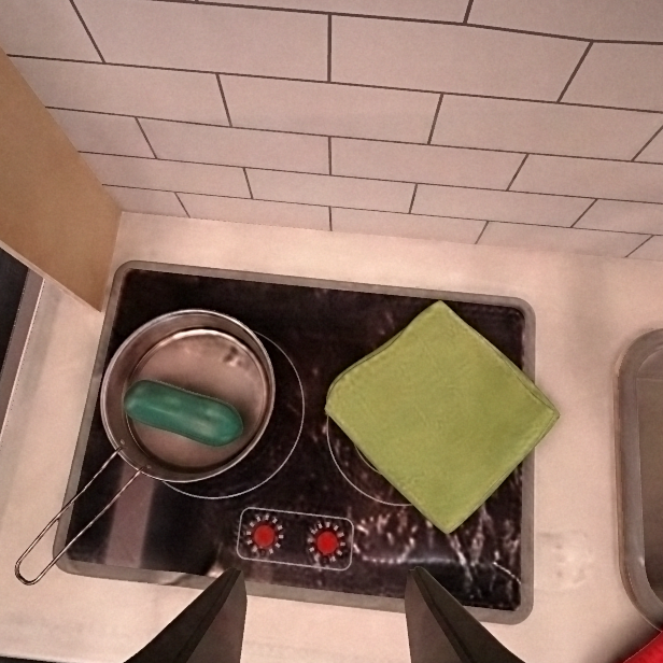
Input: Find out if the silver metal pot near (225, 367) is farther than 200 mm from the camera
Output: Yes.
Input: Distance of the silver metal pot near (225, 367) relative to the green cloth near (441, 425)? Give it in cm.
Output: 13.8 cm.
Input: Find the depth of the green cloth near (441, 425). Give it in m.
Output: 0.342 m.
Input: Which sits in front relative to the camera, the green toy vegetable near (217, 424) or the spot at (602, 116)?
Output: The spot at (602, 116).
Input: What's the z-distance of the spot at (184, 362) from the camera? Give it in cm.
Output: 35.7 cm.
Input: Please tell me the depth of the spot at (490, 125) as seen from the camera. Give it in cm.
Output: 26.1 cm.
